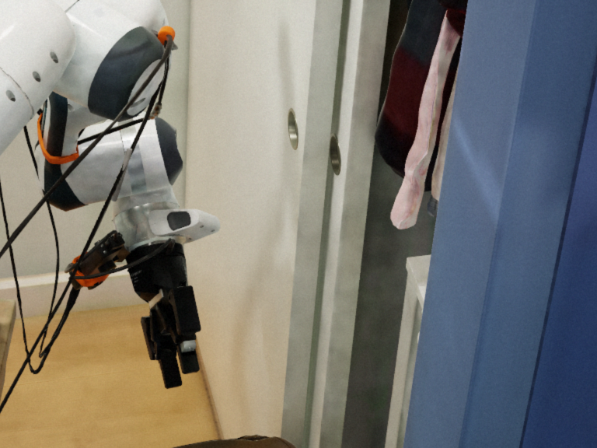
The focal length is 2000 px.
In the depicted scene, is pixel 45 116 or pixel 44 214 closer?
pixel 45 116

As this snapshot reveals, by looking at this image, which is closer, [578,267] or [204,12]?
[578,267]

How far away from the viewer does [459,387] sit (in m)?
1.67

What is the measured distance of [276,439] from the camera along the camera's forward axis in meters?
2.80

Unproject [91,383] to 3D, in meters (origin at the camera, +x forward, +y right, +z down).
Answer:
(3.482, -0.360, 0.278)

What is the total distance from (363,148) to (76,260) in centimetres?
39.1

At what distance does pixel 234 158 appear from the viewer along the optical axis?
3013 millimetres

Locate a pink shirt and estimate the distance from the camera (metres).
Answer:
(413, 190), 2.360 metres

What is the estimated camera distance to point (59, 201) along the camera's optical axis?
2.46 meters

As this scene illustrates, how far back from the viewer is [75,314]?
360.6cm

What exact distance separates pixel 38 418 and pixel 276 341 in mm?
719

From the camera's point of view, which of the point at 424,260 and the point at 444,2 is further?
the point at 424,260

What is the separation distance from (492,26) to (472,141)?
0.11 metres

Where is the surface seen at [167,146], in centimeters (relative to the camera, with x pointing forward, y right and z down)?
(246.7, -16.2, -9.5)

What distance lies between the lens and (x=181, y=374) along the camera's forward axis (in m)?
3.51

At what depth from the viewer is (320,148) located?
2540 mm

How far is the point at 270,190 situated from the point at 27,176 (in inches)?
30.06

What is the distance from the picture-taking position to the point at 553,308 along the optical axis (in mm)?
1584
